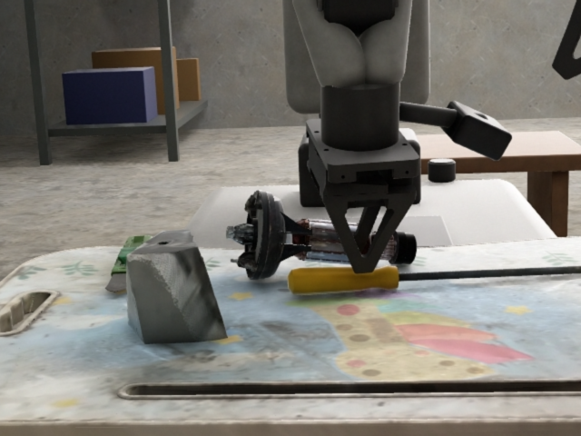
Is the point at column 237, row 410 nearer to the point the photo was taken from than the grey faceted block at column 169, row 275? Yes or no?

yes

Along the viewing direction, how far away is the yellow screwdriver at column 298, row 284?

Close to 72.9 cm.

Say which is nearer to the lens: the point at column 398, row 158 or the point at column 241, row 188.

The point at column 398, row 158 is in front.

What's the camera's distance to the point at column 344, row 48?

Close to 66.3 cm.

